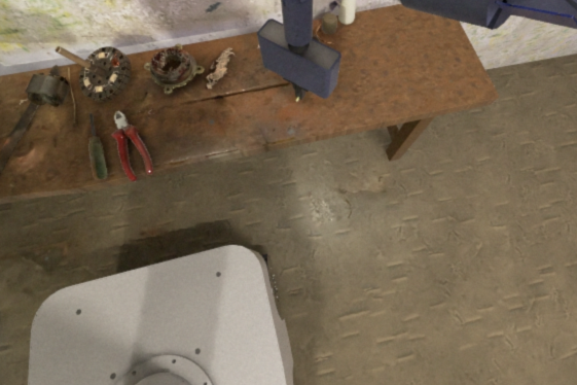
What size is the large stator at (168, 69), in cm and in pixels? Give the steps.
Physical span ≈ 10.7 cm
Edge pixels: (155, 81), (190, 53)
Span in pixels = sqrt((190 - 155)^2 + (81 - 53)^2) = 45 px
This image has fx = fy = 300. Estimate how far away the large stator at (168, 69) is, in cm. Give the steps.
Depth = focal length * physical span / span in pixels = 300 * 10.7 / 45 = 71.3 cm
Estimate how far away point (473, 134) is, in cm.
123.1
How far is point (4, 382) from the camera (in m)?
0.917
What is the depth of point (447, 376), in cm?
94.9
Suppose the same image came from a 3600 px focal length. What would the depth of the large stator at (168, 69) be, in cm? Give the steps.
Depth = focal length * physical span / span in pixels = 3600 * 10.7 / 45 = 856.0 cm
